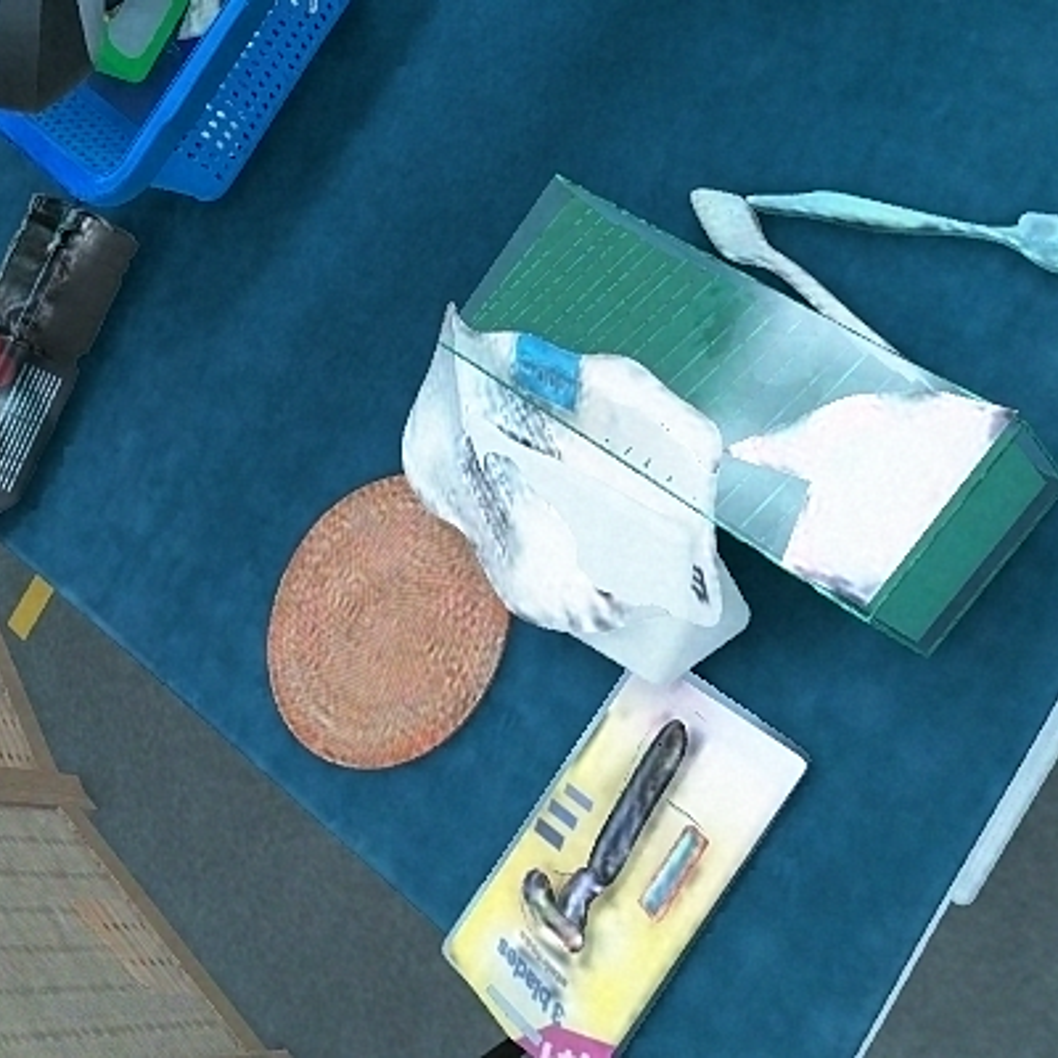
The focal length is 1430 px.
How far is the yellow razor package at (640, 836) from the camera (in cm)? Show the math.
Actual span ≈ 19.0 cm
Edge pixels: (508, 1035), (732, 699)
Span in the image = √((732 − 508)² + (1035 − 699)²) = 404 px
Distance = focal length × actual span ÷ span in the image = 1430 × 19.0 ÷ 404 = 67.3 cm
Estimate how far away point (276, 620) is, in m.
0.796
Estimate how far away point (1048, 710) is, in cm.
58.6
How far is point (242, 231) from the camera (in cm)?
89.1
